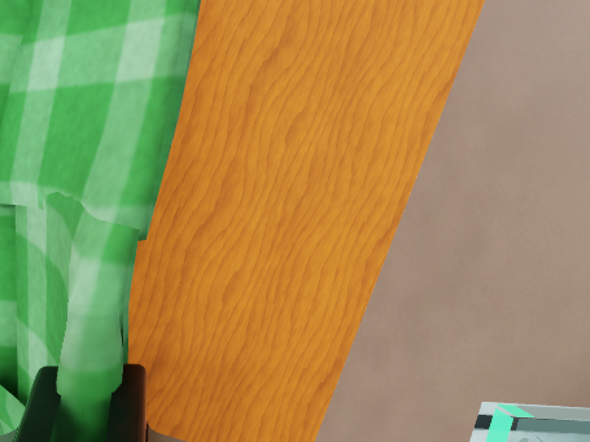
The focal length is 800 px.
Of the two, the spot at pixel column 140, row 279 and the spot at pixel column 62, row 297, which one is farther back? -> Farther: the spot at pixel column 140, row 279
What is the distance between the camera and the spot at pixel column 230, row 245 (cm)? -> It's about 30.0 cm away.
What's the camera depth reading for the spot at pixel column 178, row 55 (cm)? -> 17.3 cm.
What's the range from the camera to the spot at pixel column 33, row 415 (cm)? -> 13.5 cm, roughly.
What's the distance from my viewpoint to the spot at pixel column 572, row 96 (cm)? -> The spot at pixel column 572, row 96 sits about 52.0 cm away.
